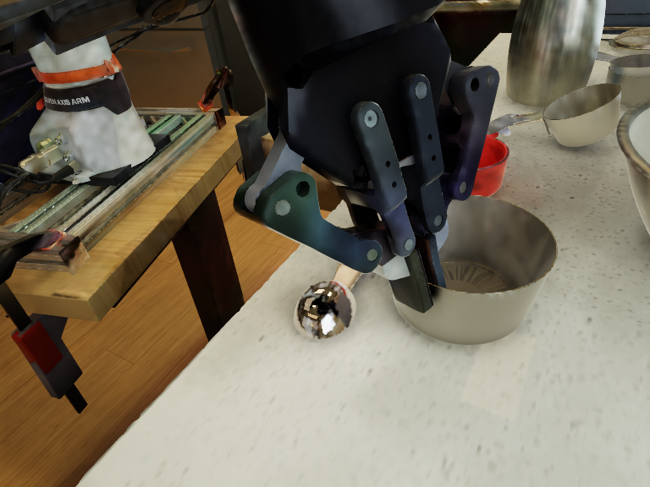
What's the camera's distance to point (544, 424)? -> 200 mm
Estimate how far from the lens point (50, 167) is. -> 769 mm
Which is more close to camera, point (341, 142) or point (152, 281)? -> point (341, 142)
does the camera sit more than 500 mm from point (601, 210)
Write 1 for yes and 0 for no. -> 0
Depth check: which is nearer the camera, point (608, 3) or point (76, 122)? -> point (76, 122)
